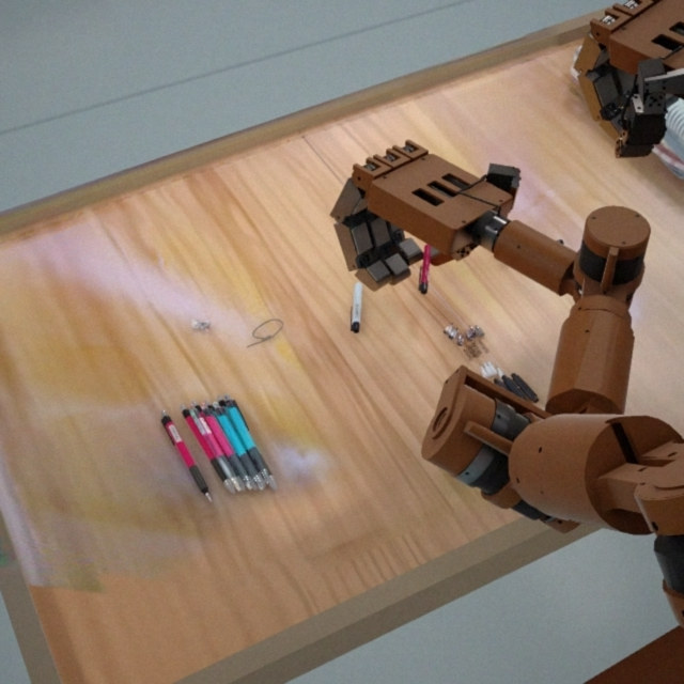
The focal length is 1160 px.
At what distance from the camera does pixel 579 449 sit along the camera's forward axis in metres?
0.79

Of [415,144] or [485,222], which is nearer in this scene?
[485,222]

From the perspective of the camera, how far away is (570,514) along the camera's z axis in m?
0.83

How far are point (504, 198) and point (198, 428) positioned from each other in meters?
0.44

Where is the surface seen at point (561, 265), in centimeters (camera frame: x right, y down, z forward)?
(23.5, -8.2, 123.7)

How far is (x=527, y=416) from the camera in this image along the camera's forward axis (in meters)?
1.01

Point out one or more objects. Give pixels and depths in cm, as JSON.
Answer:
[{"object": "pink pen", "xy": [236, 464], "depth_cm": 128.9}]

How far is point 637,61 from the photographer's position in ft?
4.15

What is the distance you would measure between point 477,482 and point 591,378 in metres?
0.16

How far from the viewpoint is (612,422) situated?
0.80 meters

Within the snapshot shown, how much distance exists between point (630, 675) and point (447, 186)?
2.269ft

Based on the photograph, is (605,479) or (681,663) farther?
(681,663)

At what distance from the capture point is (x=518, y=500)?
98.0 centimetres

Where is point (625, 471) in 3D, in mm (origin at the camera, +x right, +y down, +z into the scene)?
(187, 86, 763)

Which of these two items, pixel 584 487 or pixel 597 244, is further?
pixel 597 244

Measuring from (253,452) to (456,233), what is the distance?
33.3 cm

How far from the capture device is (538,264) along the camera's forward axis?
49.23 inches

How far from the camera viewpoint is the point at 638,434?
0.79 m
